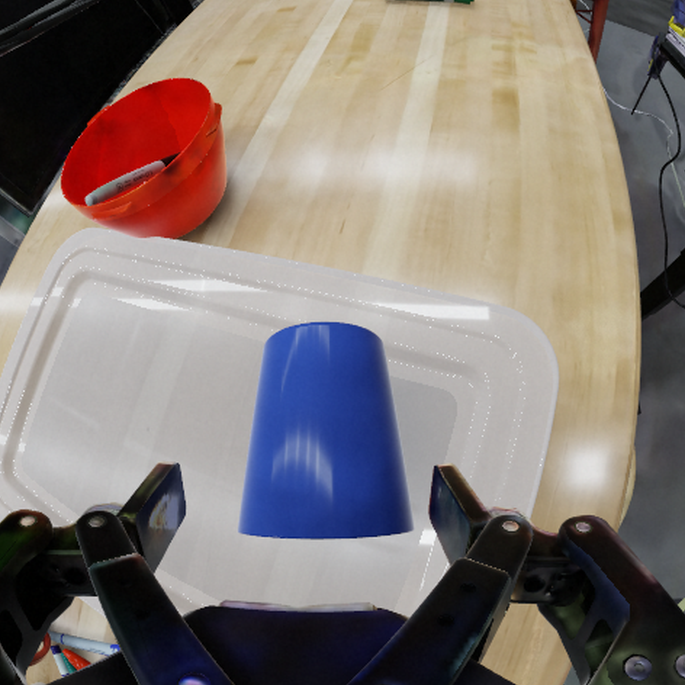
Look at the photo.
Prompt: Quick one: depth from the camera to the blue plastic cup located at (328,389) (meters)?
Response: 0.166 m

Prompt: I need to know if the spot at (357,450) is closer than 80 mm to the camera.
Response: No

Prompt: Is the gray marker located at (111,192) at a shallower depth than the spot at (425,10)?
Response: Yes

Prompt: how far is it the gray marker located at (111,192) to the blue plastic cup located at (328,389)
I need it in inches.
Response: 8.0 in

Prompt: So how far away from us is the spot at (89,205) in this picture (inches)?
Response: 8.5 in

